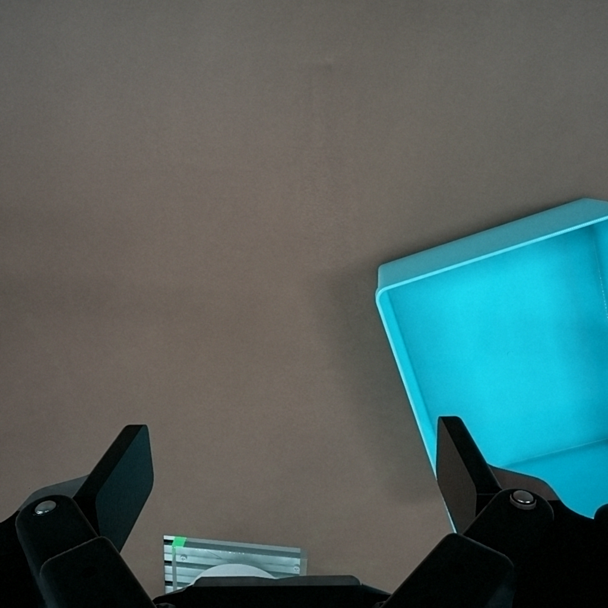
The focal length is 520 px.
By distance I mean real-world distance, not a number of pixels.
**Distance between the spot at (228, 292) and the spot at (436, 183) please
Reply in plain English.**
It comes to 260 mm.

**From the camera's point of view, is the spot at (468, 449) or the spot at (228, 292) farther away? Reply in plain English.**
Looks like the spot at (228, 292).

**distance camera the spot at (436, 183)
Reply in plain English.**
542 mm, roughly.

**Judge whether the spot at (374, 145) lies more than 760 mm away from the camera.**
no

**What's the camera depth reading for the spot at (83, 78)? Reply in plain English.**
That's 527 mm.

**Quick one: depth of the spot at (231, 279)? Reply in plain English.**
Estimated at 594 mm.

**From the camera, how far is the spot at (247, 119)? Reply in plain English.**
Around 531 mm.

